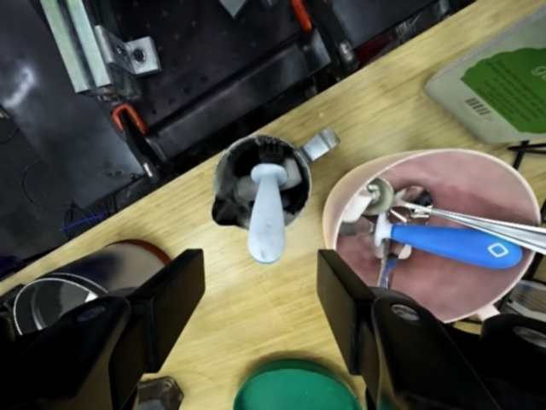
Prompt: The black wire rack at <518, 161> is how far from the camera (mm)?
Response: The depth is 181 mm.

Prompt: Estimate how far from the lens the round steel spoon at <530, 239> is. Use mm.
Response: Looks like 112 mm.

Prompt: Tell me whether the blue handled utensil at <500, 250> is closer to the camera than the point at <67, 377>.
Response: No.

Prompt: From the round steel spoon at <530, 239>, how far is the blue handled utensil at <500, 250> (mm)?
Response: Looks like 15 mm.

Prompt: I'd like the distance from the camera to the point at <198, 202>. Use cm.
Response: 22.4 cm, roughly.

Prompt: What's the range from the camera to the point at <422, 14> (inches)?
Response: 25.5 in, roughly.

